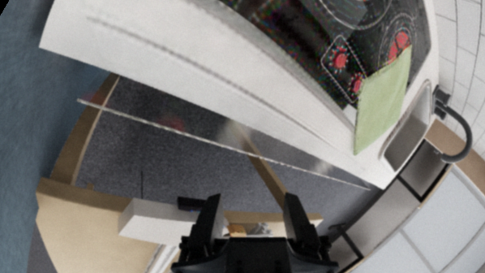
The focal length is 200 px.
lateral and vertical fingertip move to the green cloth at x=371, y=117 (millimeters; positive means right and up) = 131, 62
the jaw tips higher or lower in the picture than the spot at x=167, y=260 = higher
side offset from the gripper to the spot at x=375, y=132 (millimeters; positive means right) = 155
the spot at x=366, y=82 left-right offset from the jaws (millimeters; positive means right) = 101
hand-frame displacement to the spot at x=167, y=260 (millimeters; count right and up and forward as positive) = -109, -109, 7
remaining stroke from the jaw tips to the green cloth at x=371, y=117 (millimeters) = 61
